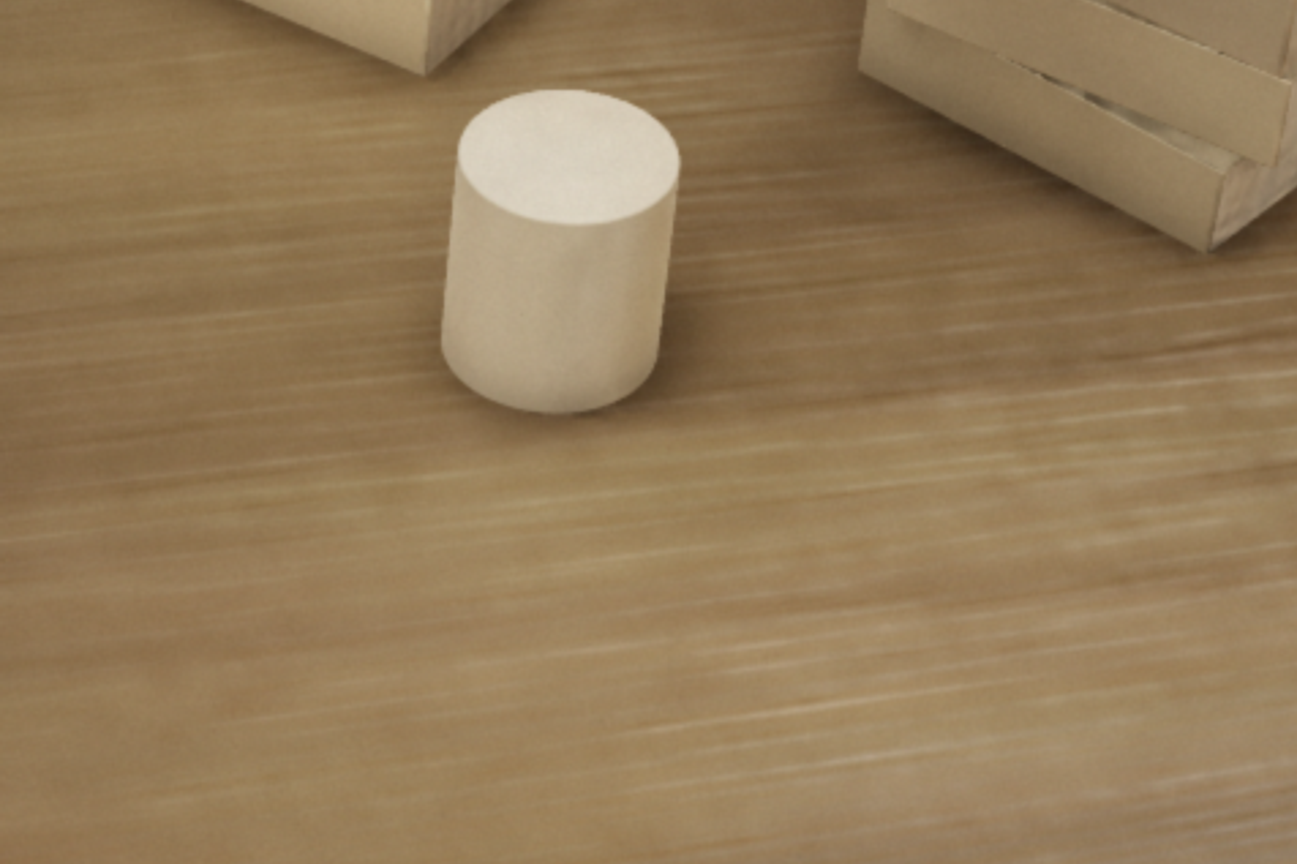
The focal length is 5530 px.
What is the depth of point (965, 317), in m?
0.74
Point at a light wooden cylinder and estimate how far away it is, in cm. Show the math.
Position in the image: (554, 342)
Endpoints: (540, 414), (576, 90)
Apparent span = √((576 - 540)² + (414 - 90)²) = 326 px
Physical span ≈ 4.2 cm
Depth = focal length × physical span / apparent span = 5530 × 4.2 / 326 = 71.2 cm
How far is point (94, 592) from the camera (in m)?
0.68
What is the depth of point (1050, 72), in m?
0.76
